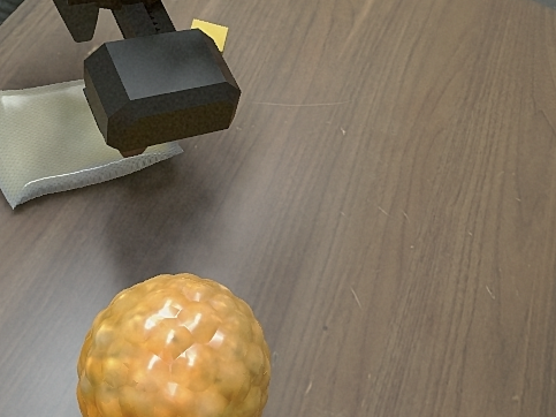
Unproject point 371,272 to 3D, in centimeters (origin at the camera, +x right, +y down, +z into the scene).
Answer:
(5.7, 3.9, 43.5)

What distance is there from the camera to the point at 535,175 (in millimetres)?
511

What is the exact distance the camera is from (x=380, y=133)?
50.1 centimetres

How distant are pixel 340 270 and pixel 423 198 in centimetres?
8.6

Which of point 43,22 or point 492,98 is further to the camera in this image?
point 492,98

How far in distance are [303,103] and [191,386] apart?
0.27 metres

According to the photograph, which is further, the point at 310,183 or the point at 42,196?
the point at 310,183

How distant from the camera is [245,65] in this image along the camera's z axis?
1.672 feet

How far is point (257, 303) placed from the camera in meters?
0.41

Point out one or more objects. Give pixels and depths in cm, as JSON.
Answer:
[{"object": "bumpy orange ball", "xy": [164, 357], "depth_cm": 27.6}]

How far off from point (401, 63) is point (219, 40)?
0.15 meters

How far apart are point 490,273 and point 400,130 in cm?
12.0

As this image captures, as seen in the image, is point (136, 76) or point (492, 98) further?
point (492, 98)

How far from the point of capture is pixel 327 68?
526 mm

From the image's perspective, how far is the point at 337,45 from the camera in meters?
0.54

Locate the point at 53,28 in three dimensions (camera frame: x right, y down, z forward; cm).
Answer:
(-15.4, -12.3, 48.9)

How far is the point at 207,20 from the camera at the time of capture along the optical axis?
0.53 metres

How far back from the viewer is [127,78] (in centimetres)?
29.9
